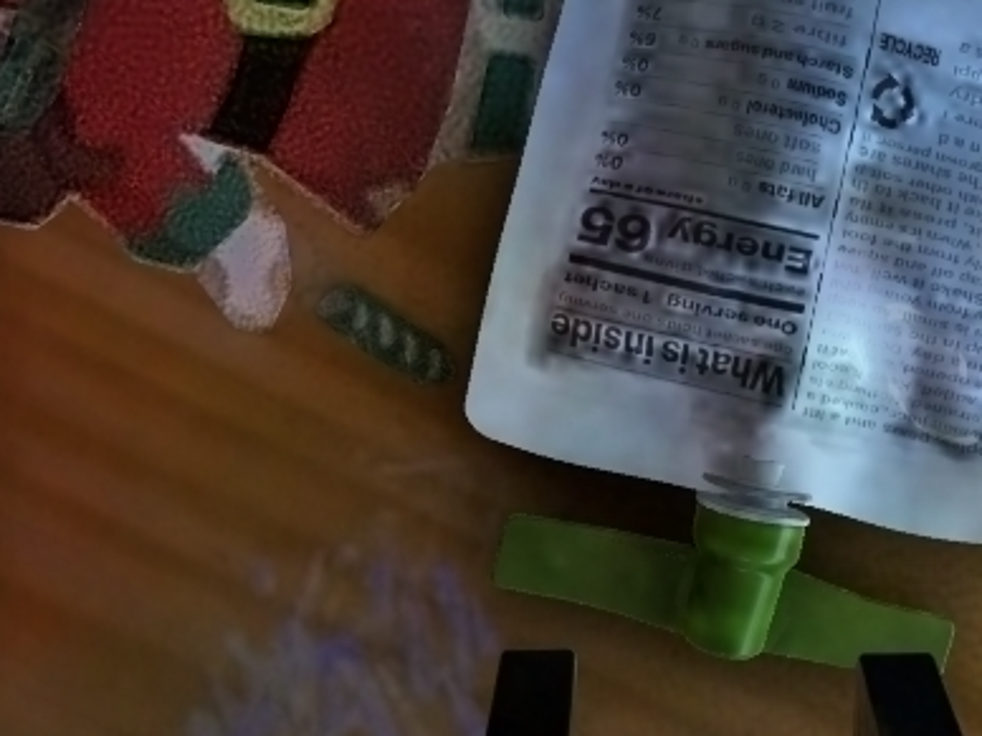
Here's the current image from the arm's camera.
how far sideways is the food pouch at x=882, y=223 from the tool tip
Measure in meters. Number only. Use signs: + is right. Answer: 0.024
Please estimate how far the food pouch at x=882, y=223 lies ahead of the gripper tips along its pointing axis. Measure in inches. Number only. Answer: 2.3
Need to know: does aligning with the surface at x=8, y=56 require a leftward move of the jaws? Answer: yes
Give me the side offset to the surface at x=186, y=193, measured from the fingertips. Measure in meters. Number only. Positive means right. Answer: -0.071
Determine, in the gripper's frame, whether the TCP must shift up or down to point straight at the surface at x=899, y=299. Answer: up
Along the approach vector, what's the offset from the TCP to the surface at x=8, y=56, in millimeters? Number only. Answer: 74
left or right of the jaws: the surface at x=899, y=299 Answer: right
